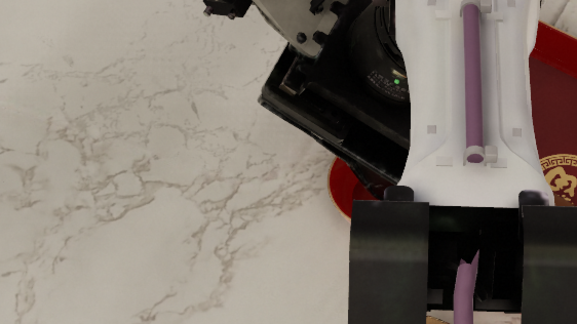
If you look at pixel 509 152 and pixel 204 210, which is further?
pixel 204 210

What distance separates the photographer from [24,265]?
1.298 m

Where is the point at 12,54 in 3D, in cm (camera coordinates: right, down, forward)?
(-16.2, -6.3, 136.5)

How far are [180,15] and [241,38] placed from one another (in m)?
0.040

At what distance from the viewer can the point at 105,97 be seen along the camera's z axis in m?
1.349

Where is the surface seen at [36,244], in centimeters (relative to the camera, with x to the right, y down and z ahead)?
(-14.2, 4.6, 130.4)

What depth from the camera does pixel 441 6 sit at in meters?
0.977

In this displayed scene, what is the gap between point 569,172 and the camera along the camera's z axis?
1311mm

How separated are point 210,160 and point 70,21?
12.8cm

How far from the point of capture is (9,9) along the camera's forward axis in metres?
1.380

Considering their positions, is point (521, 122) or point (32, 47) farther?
point (32, 47)

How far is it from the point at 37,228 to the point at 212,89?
0.132m

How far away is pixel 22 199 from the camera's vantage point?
1.318 meters

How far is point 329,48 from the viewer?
1192mm

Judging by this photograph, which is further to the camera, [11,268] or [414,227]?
[11,268]

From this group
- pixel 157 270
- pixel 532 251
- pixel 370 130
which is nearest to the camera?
pixel 532 251

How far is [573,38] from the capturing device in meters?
1.332

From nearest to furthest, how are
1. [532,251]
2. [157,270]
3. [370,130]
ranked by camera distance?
[532,251], [370,130], [157,270]

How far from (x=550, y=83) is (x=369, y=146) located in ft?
0.573

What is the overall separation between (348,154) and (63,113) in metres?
0.214

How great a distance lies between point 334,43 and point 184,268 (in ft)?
0.580

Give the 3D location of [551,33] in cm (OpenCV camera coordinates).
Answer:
(15.2, -7.4, 133.8)

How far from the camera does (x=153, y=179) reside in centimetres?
132.1
